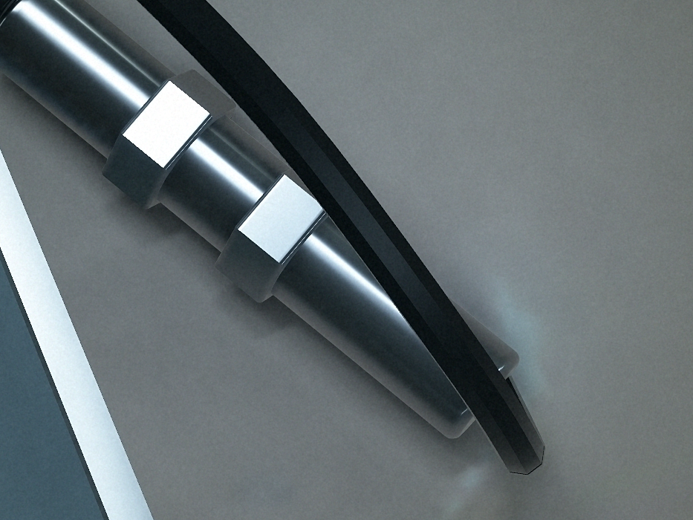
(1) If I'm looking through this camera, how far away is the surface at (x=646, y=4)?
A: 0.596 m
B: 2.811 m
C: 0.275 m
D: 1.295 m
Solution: A
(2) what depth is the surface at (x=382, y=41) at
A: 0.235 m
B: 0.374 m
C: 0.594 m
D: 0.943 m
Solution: C
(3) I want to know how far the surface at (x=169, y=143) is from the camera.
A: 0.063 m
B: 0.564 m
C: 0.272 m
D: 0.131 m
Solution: B
